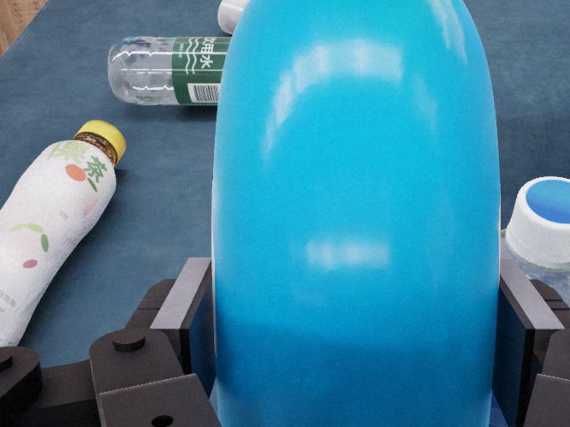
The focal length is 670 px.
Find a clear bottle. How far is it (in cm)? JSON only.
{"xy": [183, 58], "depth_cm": 61.9}
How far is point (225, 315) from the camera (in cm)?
12.4
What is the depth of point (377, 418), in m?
0.12
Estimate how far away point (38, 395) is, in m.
0.10
